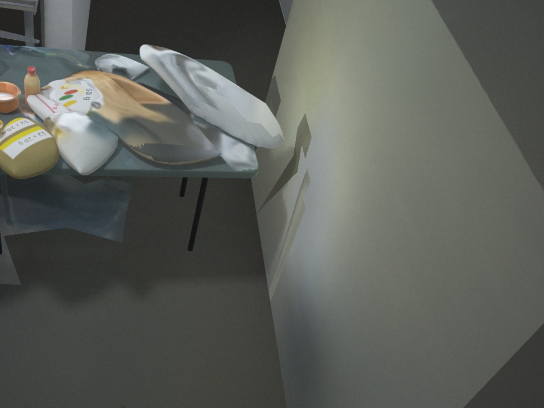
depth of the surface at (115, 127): 2.33 m
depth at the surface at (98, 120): 2.35 m
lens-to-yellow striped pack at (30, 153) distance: 2.12 m
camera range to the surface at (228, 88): 2.41 m
